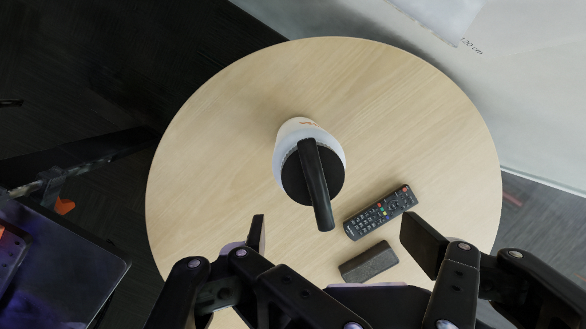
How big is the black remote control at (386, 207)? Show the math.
Actual span ≈ 15.8 cm
Edge pixels: (346, 233), (412, 192)
Span in pixels = √((412 − 346)² + (233 − 192)²) = 78 px
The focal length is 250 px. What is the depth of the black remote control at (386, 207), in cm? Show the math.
Depth = focal length × actual span ÷ span in pixels = 250 × 15.8 ÷ 78 = 50.6 cm
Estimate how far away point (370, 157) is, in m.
0.507
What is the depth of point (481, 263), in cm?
10.9
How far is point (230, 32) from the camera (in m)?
1.038
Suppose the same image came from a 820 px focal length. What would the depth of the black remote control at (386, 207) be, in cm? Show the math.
Depth = focal length × actual span ÷ span in pixels = 820 × 15.8 ÷ 78 = 166.1 cm
